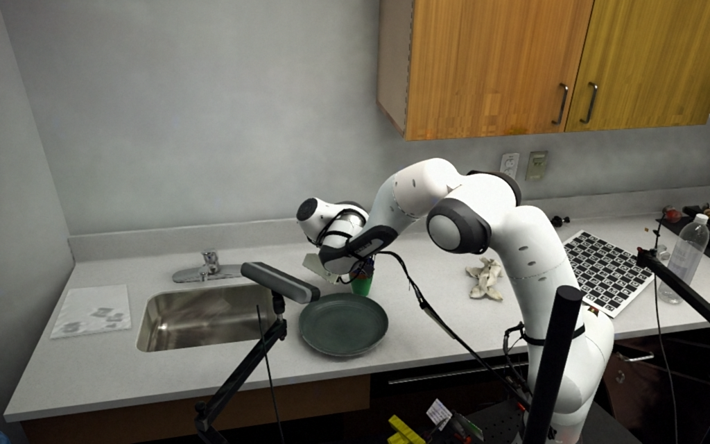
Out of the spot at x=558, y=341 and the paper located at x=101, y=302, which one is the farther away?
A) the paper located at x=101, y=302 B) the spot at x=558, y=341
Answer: A
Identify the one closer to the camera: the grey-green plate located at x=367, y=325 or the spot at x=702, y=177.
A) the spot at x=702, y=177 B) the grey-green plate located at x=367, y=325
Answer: B
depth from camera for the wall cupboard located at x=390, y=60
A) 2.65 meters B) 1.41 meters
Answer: B
